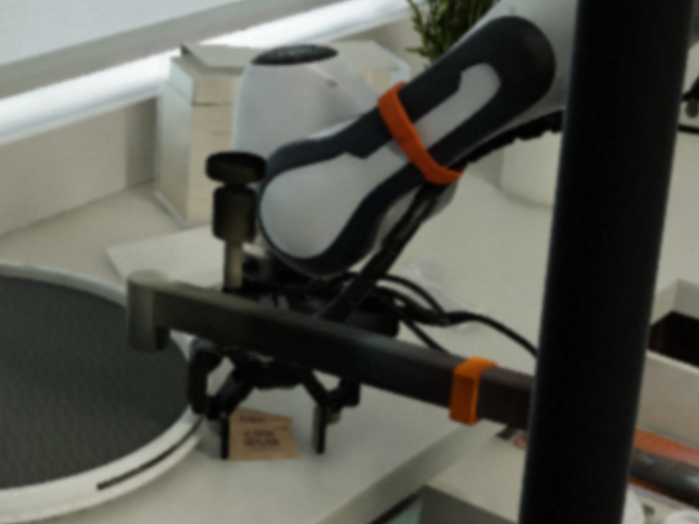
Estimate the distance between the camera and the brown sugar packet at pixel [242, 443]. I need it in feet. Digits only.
4.7
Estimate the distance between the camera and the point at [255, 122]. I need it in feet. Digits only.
4.2
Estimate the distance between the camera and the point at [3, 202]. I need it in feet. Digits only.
5.9
